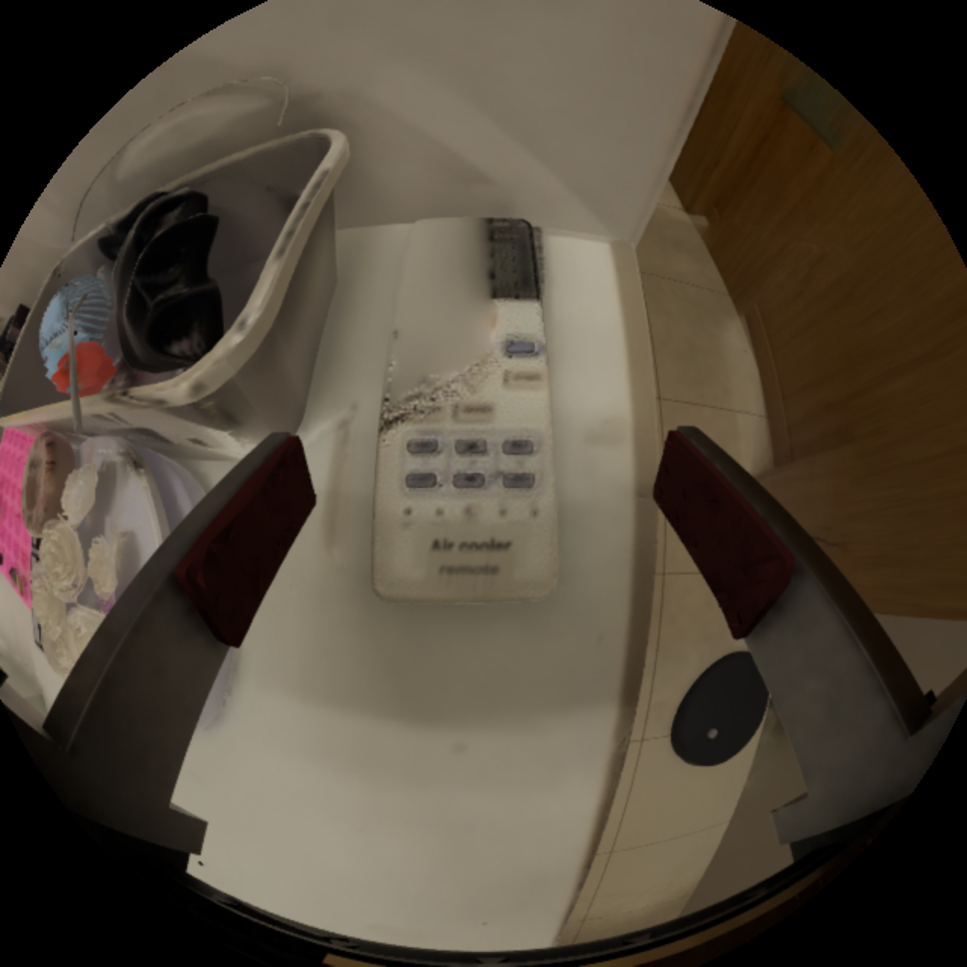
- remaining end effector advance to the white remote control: 0.042 m
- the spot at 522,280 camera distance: 0.120 m
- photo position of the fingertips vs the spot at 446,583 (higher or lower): higher
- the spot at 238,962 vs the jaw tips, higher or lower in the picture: lower
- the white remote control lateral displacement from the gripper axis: left 0.007 m
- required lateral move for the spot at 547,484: right
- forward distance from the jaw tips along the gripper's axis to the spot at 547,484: 0.028 m
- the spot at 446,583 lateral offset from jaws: left 0.011 m
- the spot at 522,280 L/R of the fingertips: right
